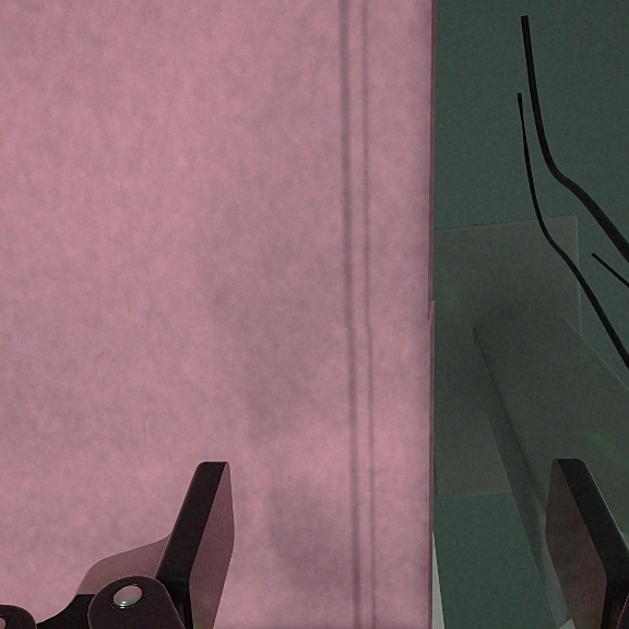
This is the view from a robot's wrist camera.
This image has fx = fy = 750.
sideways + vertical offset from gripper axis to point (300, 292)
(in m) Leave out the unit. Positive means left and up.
[+0.020, +0.039]
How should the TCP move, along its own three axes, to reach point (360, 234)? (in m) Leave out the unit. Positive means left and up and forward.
[+0.006, +0.052, +0.017]
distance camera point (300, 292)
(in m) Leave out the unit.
0.167
